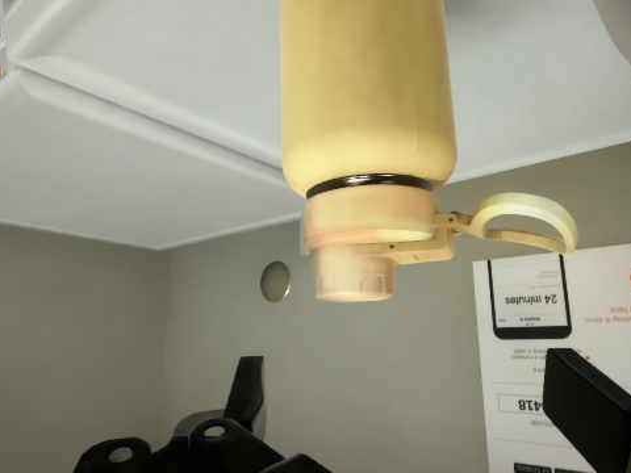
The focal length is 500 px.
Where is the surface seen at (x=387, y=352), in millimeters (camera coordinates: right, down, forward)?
(147, 239, 1042)

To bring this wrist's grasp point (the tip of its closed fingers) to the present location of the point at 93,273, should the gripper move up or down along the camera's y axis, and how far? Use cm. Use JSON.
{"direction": "down", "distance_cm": 6.1}

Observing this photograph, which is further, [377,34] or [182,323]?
[182,323]

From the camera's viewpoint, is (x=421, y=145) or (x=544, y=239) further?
(x=544, y=239)

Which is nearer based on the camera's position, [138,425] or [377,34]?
[377,34]

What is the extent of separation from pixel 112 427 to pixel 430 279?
0.95 m

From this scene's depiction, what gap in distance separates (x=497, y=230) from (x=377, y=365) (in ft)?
2.75

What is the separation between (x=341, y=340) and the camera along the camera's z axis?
44.02 inches

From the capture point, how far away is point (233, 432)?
0.11 meters

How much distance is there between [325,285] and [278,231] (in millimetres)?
1061

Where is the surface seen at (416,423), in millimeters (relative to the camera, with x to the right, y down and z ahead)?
(193, 361, 977)

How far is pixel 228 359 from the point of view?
1334 millimetres

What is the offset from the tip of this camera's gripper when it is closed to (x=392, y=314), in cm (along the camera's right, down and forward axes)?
(13.2, 12.0, 88.1)

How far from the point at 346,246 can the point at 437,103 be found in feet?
0.26

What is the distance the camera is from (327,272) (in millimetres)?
241

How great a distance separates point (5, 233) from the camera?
4.009 feet

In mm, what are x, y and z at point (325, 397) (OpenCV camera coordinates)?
(21, 357, 1119)

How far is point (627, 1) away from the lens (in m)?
0.18

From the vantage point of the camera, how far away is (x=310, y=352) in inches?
45.87

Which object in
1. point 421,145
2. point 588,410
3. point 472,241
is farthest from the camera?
point 472,241

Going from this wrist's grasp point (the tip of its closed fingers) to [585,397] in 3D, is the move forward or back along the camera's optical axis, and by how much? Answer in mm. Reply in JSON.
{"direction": "back", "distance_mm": 34}

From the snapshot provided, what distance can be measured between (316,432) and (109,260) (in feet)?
2.47

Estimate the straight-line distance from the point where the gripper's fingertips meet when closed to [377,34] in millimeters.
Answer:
149

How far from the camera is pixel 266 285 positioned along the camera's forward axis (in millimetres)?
1286

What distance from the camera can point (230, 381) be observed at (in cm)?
131.3

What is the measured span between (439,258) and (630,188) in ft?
2.39

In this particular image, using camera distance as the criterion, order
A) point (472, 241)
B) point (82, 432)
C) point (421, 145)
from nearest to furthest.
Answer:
1. point (421, 145)
2. point (472, 241)
3. point (82, 432)
